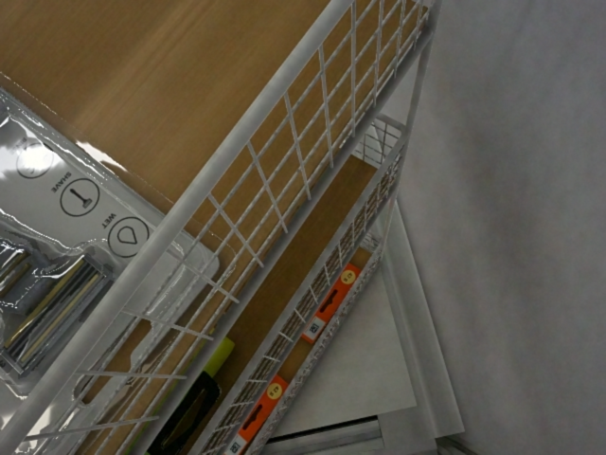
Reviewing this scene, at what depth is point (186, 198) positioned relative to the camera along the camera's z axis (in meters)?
0.102

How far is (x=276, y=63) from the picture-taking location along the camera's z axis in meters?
0.192

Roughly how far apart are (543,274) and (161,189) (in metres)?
0.196

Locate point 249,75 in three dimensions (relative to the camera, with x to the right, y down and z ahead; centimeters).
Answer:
(-2.1, -6.0, 19.2)

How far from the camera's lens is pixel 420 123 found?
0.426 meters

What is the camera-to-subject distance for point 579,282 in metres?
0.218

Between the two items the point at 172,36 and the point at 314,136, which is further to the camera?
the point at 172,36

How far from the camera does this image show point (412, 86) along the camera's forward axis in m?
0.426

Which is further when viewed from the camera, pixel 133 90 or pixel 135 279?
pixel 133 90

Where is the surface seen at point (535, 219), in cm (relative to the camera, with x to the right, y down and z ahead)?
(11.9, -0.4, 24.7)

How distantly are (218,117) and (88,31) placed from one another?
7.4cm

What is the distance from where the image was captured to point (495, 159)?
11.03 inches

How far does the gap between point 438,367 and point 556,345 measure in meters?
0.313

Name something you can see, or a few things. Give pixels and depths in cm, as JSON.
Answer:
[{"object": "white wire shelf", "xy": [64, 373], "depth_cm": 9.3}]

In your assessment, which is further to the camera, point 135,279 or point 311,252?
point 311,252

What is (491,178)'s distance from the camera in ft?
0.960

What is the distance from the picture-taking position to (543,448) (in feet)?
1.028

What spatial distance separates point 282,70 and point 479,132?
0.218 m
